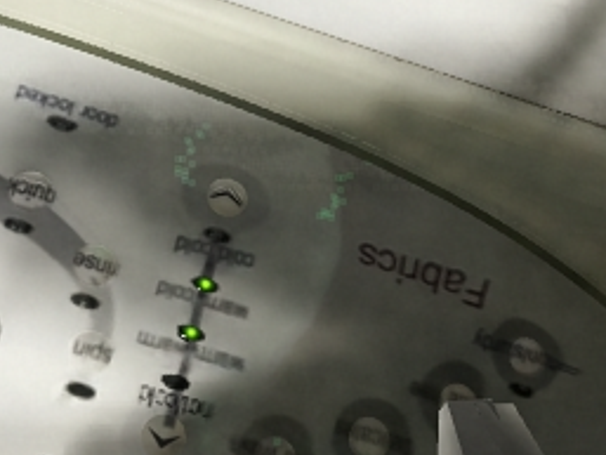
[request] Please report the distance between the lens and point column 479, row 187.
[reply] 303 mm from the camera.
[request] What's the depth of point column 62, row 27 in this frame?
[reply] 287 mm, roughly.
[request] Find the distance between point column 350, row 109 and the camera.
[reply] It's roughly 301 mm from the lens.
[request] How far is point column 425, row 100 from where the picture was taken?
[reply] Maybe 308 mm.
